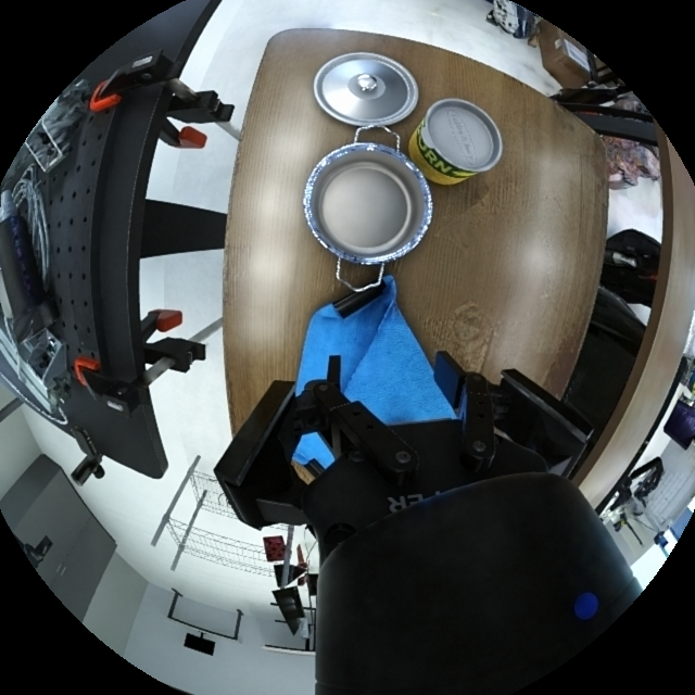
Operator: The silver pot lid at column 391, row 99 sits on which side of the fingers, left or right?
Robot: right
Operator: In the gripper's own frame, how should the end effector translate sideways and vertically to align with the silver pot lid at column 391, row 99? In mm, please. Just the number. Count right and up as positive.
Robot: [17, 222]
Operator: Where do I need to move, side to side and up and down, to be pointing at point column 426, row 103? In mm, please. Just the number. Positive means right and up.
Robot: [51, 224]
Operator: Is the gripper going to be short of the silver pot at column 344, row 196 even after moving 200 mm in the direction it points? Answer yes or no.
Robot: No
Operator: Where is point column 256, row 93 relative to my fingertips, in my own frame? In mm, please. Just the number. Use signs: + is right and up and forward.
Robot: [-110, 238, 87]
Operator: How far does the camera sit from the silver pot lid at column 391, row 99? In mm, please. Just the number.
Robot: 164
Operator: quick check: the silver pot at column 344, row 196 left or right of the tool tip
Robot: left
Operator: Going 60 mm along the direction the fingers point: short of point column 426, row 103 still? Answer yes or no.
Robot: Yes
